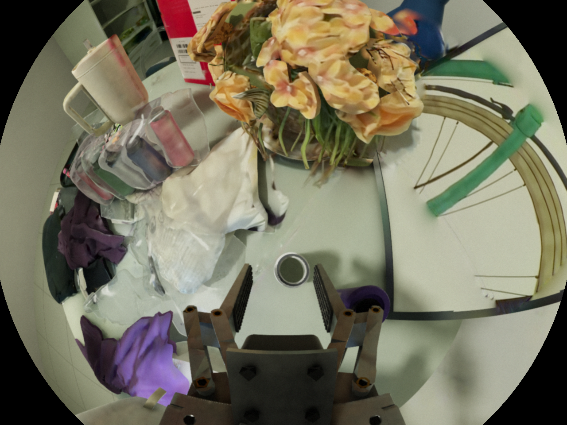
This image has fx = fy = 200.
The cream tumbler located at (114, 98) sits 23 cm from the camera.
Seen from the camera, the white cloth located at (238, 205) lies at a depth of 30 cm.
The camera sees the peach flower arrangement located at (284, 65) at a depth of 14 cm.
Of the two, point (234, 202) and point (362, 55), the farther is point (234, 202).
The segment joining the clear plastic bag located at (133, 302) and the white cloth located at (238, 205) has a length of 29 cm.
